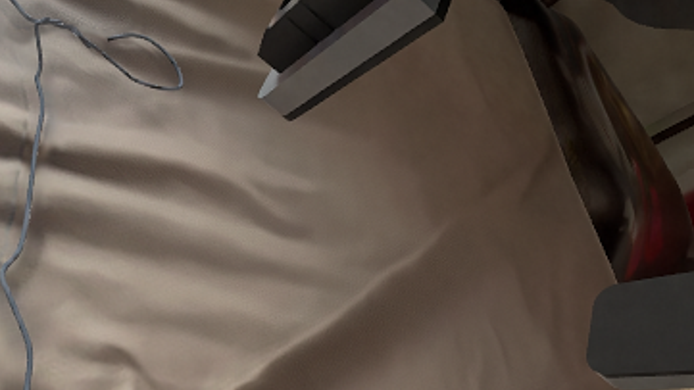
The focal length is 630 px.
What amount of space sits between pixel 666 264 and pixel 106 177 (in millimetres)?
794

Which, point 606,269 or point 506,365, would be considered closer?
point 506,365

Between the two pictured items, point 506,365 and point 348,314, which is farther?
point 506,365

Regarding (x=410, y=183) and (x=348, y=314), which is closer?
(x=348, y=314)

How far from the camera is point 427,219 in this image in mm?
489

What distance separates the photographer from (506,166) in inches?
24.21

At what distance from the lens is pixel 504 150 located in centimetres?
62.9

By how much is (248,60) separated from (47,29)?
14.6 centimetres

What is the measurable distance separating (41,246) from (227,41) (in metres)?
0.22

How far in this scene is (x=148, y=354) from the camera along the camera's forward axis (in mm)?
285

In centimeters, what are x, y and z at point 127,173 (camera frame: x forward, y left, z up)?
(32.5, 11.9, 1.2)

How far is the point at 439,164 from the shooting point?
1.769 ft

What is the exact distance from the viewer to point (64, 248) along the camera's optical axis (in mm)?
282

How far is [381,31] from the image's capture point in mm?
87

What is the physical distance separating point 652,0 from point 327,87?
0.146 feet

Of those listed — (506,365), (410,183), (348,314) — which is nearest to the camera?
(348,314)

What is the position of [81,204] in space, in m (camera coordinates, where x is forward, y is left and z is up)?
(0.300, 0.134, -0.005)

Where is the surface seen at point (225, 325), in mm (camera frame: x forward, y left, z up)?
(321, 64, -68)

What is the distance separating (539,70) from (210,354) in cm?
64.5

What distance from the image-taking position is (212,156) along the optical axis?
376mm

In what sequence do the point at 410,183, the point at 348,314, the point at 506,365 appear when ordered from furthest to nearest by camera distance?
the point at 410,183, the point at 506,365, the point at 348,314

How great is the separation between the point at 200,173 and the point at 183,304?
0.278 ft

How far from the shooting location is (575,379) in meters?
0.51
